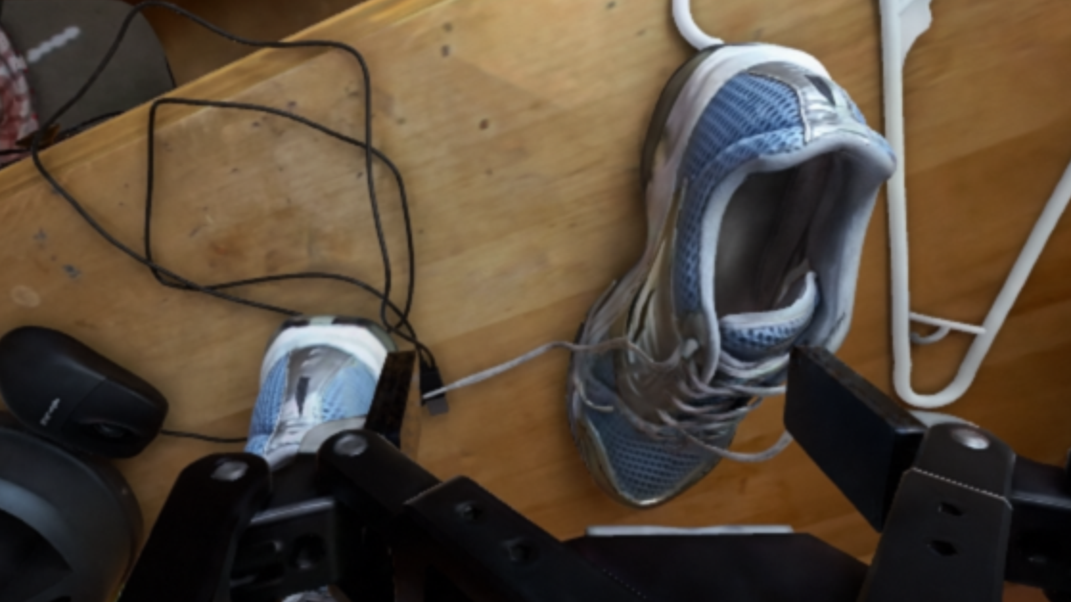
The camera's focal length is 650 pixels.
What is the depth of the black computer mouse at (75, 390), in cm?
37.8
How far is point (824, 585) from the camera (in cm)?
7.9
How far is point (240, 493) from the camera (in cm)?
9.6
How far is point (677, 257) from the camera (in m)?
0.280
